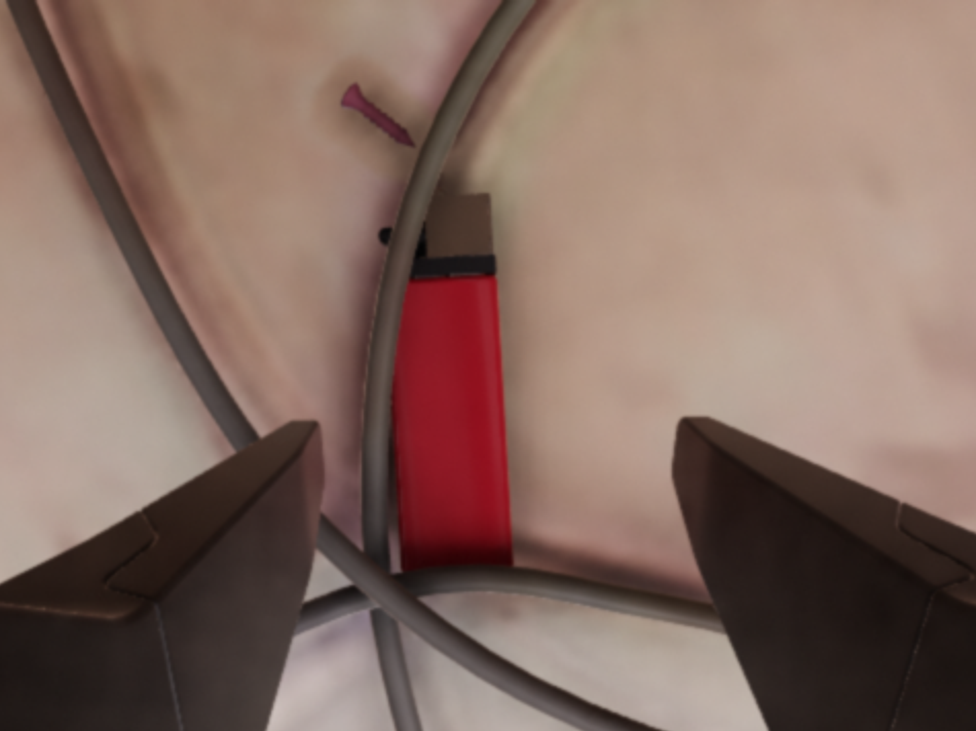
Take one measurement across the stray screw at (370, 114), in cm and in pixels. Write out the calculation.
Physical span: about 1.5 cm
Opposite edges: (347, 92), (400, 143)
Apparent span = sqrt((400 - 347)^2 + (143 - 92)^2) = 74 px
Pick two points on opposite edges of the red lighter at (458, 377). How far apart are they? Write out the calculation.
Physical span: about 2.3 cm
Opposite edges: (392, 381), (502, 375)
Apparent span = sqrt((502 - 392)^2 + (381 - 375)^2) = 110 px
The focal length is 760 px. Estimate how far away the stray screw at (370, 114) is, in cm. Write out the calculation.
Depth = focal length * physical span / apparent span = 760 * 1.5 / 74 = 15.4 cm
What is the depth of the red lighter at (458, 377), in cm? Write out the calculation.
Depth = focal length * physical span / apparent span = 760 * 2.3 / 110 = 15.9 cm
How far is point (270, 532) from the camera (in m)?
0.084
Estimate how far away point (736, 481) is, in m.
0.090
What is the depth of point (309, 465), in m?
0.099
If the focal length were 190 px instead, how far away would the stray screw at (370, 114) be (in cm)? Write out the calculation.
Depth = focal length * physical span / apparent span = 190 * 1.5 / 74 = 3.9 cm
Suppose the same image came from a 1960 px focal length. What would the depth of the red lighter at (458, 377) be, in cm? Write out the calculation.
Depth = focal length * physical span / apparent span = 1960 * 2.3 / 110 = 41.0 cm
